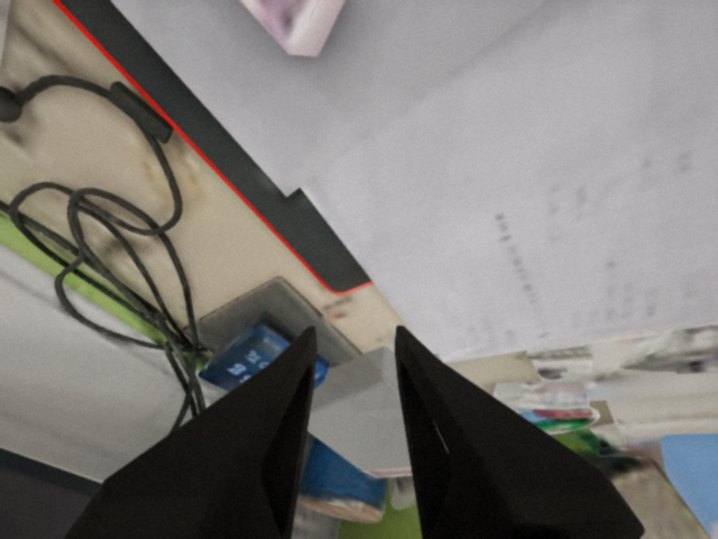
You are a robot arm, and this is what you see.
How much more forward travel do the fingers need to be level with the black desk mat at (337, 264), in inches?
~4 in
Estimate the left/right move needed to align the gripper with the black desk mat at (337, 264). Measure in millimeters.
left: 14 mm
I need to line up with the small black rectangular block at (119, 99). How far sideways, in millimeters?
left: 136 mm
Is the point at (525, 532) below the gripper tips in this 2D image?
yes
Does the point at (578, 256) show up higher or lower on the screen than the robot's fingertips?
higher
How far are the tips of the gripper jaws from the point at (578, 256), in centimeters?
~15 cm
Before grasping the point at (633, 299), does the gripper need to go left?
no
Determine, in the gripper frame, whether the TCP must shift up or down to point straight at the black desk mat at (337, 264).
down
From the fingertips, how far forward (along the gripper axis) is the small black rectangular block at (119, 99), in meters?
~0.09 m
